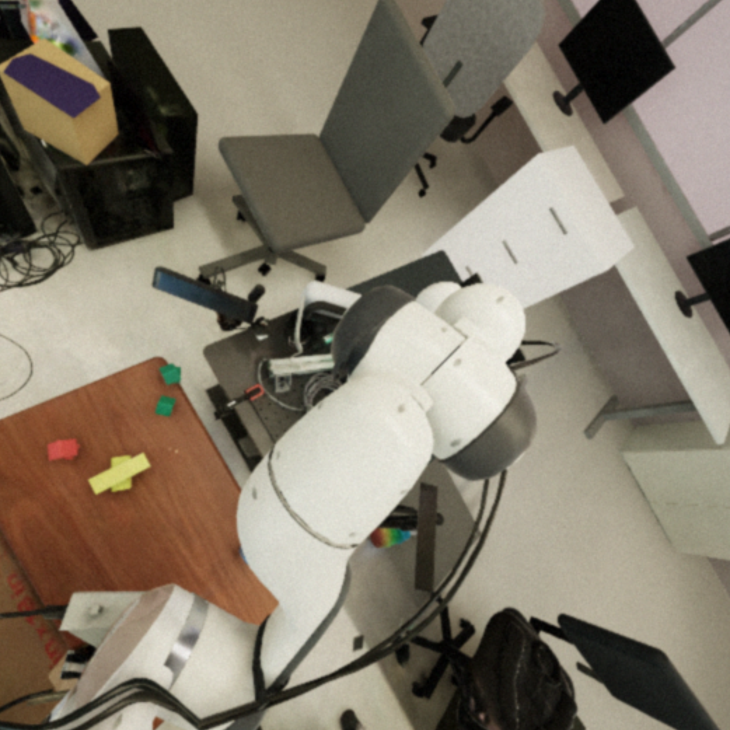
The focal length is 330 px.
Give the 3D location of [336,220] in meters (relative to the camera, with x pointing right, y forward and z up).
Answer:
(-0.129, 1.395, 0.611)

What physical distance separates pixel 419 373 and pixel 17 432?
0.72 meters

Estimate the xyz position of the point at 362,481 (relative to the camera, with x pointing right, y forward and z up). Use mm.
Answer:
(-4, 226, -81)

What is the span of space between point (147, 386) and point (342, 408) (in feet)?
1.99

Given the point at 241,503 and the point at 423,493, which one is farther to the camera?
the point at 423,493

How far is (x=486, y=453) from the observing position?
28.3 cm

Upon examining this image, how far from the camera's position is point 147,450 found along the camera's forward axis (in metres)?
0.62

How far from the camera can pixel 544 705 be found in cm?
118.4

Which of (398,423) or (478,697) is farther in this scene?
(478,697)

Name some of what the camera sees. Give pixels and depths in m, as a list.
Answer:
- tan box (42,107): 0.838 m
- chair (390,138): 1.229 m

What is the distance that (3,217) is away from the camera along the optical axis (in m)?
1.08

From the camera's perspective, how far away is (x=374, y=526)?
0.827ft

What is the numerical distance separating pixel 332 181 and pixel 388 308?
1376 mm

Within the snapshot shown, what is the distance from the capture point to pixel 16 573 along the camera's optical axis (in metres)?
0.49

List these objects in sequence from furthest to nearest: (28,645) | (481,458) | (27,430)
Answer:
1. (27,430)
2. (28,645)
3. (481,458)

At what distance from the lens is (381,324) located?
0.984 feet

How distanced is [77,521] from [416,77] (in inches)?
58.11

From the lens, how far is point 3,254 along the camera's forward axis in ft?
3.73
